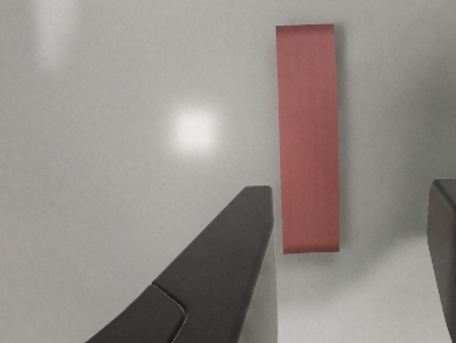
- The point at 65,22 - up or down from the gripper axis in the wrist image?
Options: up | down
- up
- fingertips to the point at 15,170 under 20cm?
Options: Yes | No
- Yes
- what's the forward distance to the point at 65,22 from the fingertips along the gripper's pointing direction
Options: 2.6cm | 1.8cm | 3.9cm | 5.7cm
- 3.9cm
- For alignment with the point at 65,22, would you move the gripper left or right?
Options: right | left
- left
